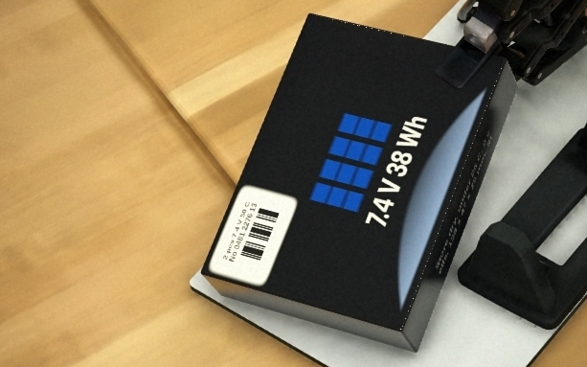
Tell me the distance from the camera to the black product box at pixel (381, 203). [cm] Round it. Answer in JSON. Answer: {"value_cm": 119}
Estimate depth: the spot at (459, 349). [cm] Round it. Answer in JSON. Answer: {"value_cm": 119}
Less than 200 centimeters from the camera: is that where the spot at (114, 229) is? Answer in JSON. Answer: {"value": true}
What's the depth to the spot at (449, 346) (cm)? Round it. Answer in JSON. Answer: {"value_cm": 119}
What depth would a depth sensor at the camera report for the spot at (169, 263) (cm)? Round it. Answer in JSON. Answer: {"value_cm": 126}
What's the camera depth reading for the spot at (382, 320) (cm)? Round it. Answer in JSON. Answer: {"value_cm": 116}
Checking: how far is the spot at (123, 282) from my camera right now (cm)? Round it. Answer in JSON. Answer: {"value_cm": 126}
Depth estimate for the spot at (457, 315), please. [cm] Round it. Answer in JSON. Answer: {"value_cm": 120}
